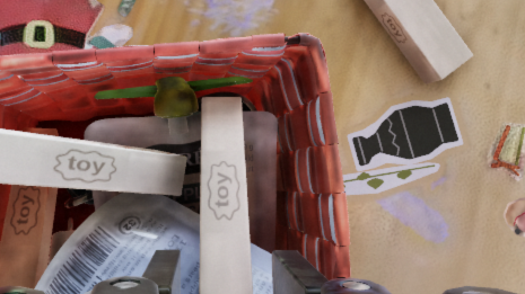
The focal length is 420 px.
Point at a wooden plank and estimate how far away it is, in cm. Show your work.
Location: (224, 267)
Edges: (200, 216), (248, 216)
Size in pixels = 248 - 200 = 48 px
Physical size ≈ 1.4 cm
Depth = focal length * physical size / size in pixels = 420 * 1.4 / 48 = 12.2 cm
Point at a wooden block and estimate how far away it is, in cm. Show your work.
Location: (79, 159)
Edges: (60, 187), (67, 137)
Size in pixels = sqrt((67 - 60)^2 + (187 - 137)^2) = 50 px
Physical size ≈ 1.5 cm
Depth = focal length * physical size / size in pixels = 420 * 1.5 / 50 = 12.6 cm
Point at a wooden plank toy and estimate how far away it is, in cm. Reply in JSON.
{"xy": [402, 11], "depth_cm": 23.0}
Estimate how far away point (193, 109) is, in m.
0.166
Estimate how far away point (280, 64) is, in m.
0.167
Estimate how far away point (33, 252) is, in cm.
15.8
